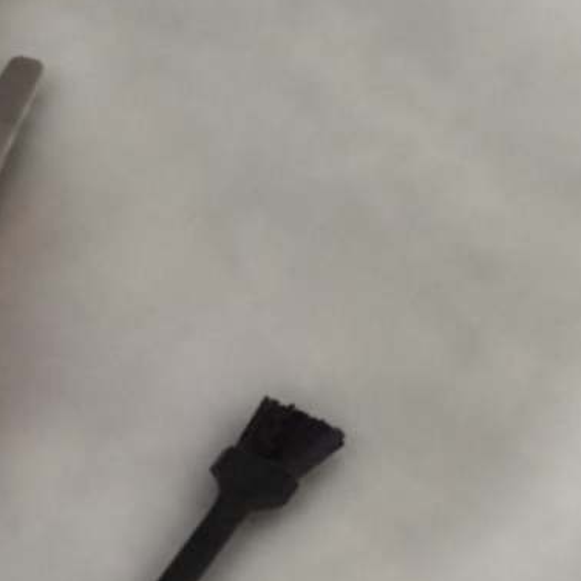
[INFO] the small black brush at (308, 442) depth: 52 centimetres
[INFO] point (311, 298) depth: 55 centimetres
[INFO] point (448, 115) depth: 58 centimetres
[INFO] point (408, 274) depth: 56 centimetres
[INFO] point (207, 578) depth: 51 centimetres
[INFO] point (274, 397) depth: 54 centimetres
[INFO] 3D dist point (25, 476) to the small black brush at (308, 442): 5 centimetres
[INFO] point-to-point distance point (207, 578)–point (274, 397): 4 centimetres
